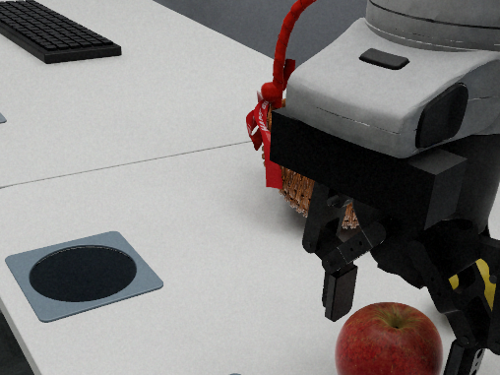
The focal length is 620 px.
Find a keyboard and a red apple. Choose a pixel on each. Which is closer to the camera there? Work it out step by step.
Keyboard: pixel (21, 24), depth ≈ 107.6 cm
Red apple: pixel (381, 374), depth ≈ 37.3 cm
Comparison: 37.3 < 107.6
Answer: red apple
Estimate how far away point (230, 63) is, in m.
1.062
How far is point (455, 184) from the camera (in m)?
0.261
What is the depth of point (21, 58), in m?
0.986
